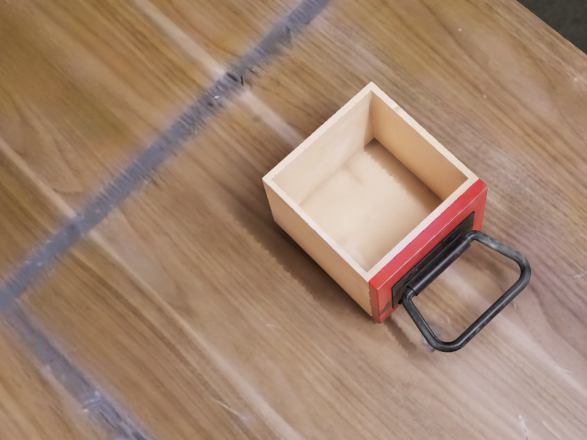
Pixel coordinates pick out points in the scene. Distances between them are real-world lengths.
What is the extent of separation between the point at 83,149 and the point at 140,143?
0.048 metres

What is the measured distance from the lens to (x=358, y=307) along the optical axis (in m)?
0.961

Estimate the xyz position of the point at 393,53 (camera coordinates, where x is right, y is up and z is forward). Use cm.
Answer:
(8.4, 13.9, 103.6)

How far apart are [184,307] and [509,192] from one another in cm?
27.3

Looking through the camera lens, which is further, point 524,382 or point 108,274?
point 108,274

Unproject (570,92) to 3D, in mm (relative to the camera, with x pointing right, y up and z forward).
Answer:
(226, 104, 1009)

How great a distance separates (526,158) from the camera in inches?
39.07

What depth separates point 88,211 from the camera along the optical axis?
39.78 inches

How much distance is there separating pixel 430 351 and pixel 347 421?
8.3 centimetres

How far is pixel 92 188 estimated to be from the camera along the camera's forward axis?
101.7cm

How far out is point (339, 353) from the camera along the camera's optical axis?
950 mm

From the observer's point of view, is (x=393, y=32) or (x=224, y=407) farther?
(x=393, y=32)

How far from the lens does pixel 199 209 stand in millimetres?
1002

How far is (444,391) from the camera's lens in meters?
0.932

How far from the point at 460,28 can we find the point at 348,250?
0.714ft

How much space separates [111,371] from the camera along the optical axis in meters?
0.961
